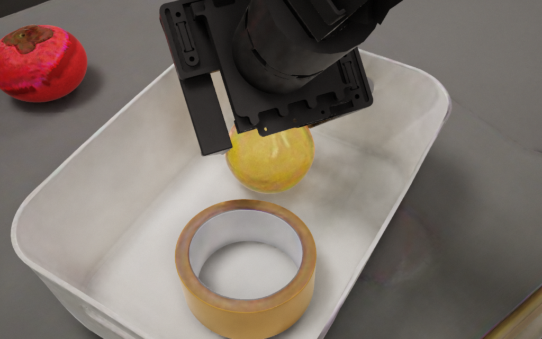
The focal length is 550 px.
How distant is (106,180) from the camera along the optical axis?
0.408 metres

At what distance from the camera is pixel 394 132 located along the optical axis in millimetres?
471

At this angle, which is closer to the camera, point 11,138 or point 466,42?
point 11,138

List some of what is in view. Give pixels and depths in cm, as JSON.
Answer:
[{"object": "yellow tape", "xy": [272, 225], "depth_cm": 41.0}, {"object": "red persimmon", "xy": [25, 55], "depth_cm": 51.1}]

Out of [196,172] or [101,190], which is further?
[196,172]

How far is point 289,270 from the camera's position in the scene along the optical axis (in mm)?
417

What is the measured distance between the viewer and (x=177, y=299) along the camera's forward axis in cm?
40.4

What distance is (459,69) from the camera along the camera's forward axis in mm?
574

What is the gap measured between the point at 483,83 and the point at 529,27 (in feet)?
0.394

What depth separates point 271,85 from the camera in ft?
1.083

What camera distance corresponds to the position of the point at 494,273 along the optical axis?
41.3cm

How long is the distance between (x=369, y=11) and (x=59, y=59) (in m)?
0.394

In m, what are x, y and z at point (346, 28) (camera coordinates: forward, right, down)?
(0.255, 0.035, -0.065)

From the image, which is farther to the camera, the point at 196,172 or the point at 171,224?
the point at 196,172

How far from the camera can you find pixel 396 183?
0.471 meters

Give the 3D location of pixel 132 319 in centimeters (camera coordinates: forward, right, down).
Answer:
(39.5, -9.9, 10.7)

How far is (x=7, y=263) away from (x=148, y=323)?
13.0 cm

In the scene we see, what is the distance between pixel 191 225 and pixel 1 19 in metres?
0.434
